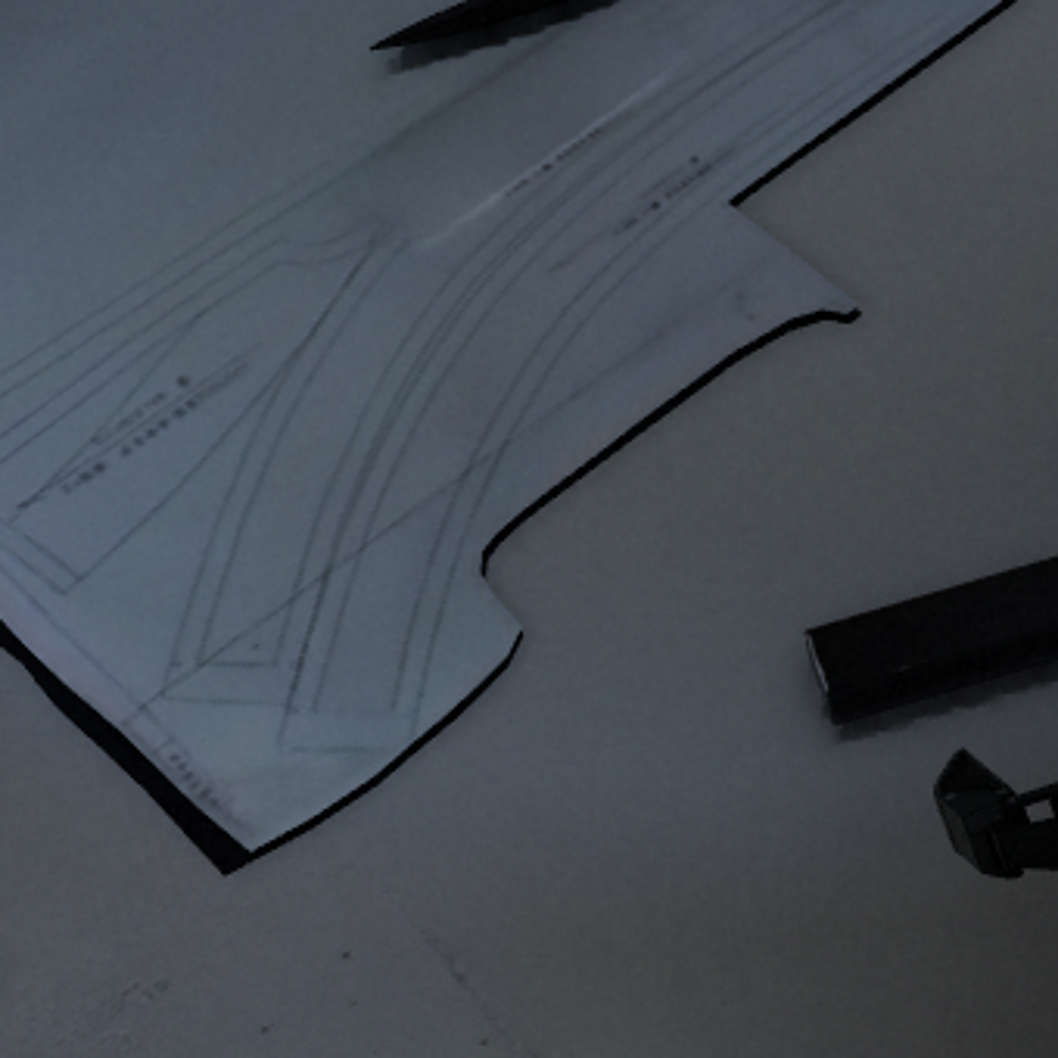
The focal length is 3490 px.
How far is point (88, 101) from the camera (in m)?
1.844
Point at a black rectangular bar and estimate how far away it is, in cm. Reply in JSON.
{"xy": [916, 636], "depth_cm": 155.9}
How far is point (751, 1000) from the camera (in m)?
1.487
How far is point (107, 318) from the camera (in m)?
1.752
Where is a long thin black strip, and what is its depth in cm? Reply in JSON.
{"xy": [122, 754], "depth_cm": 159.9}
